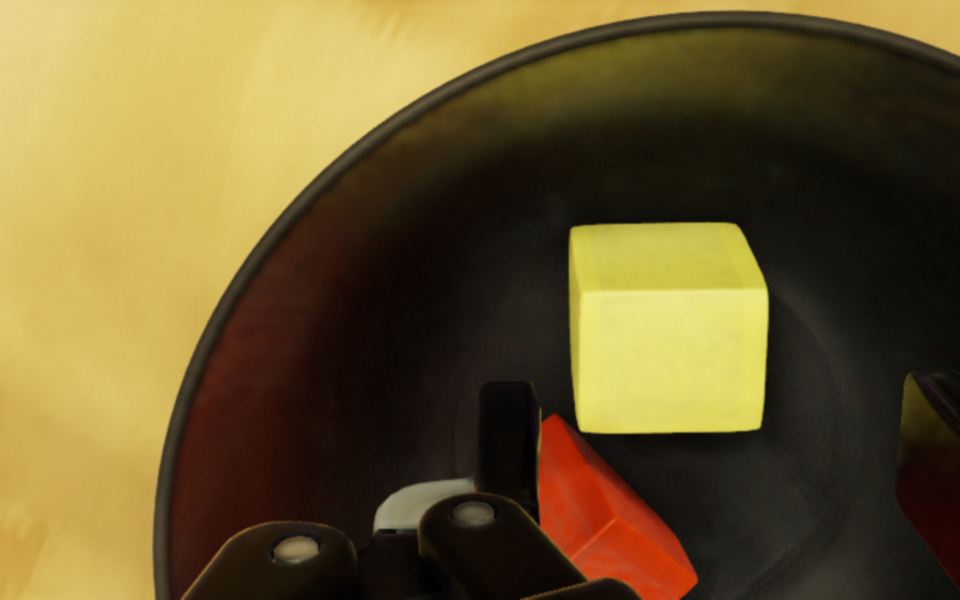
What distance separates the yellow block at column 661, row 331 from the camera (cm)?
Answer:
Somewhere near 19.8 cm.
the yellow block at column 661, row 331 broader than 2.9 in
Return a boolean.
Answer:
false
